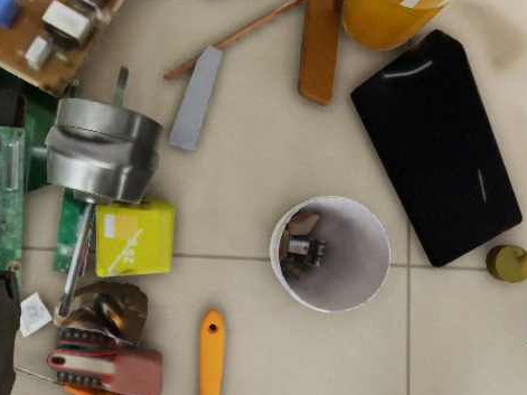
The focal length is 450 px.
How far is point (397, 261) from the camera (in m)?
0.37
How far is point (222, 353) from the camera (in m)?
0.35
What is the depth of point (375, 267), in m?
0.33
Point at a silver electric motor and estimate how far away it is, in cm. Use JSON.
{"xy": [109, 141], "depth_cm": 29.3}
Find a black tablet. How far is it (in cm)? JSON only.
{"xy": [459, 214], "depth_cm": 36.0}
